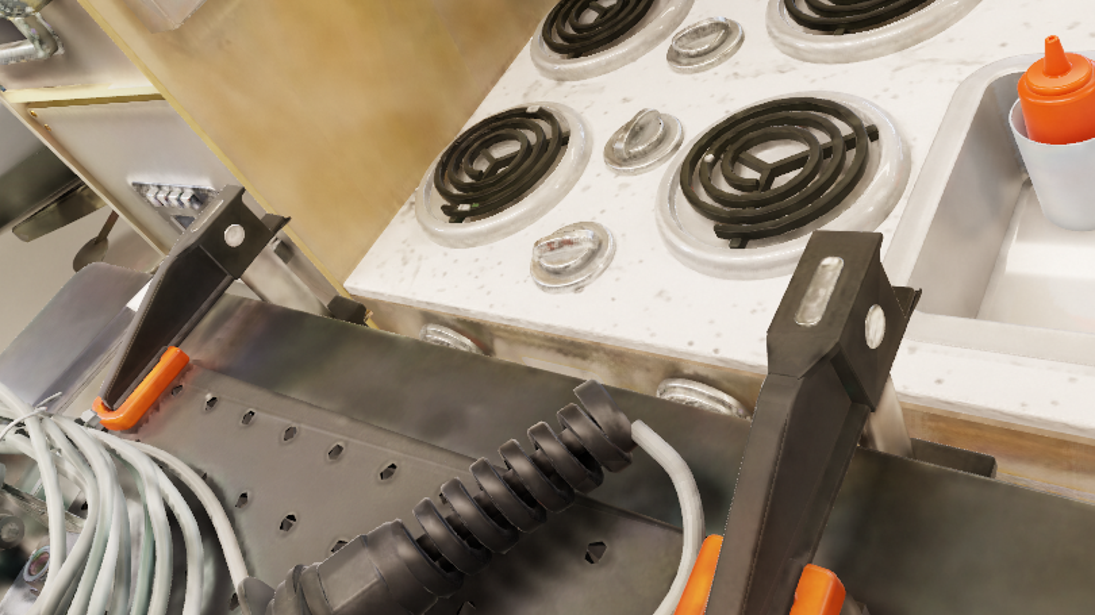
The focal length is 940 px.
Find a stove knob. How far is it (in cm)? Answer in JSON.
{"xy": [575, 239], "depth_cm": 53.2}
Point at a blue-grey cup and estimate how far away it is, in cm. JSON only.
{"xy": [1072, 187], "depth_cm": 44.8}
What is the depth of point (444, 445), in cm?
28.6
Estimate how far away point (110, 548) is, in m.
0.27
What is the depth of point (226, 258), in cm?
38.1
